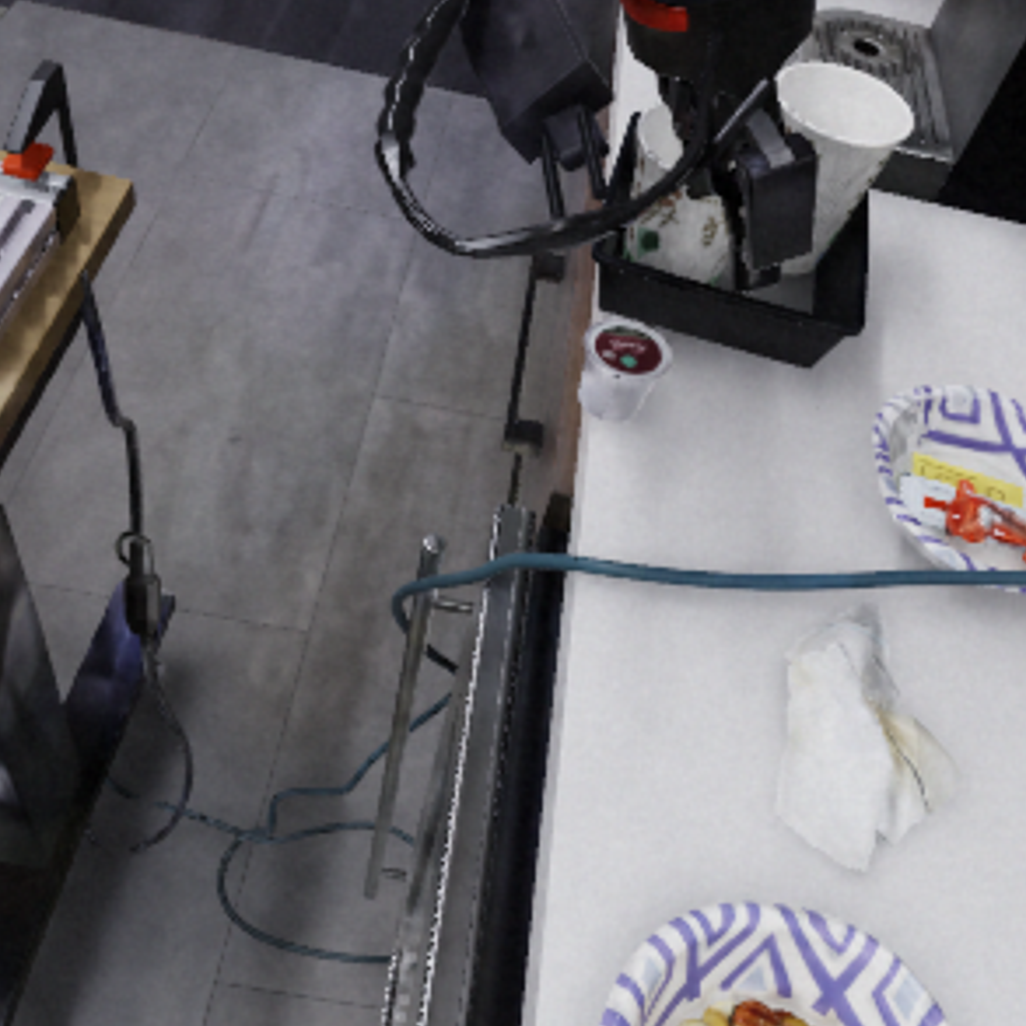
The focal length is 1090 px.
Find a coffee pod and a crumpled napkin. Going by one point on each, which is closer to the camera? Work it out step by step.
Coffee pod: at (611, 358), depth ≈ 61.4 cm
Crumpled napkin: at (821, 768), depth ≈ 51.3 cm
Depths: 51.3 < 61.4
Answer: crumpled napkin
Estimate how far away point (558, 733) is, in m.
0.528
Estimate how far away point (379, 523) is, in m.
1.626
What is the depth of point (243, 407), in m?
1.719
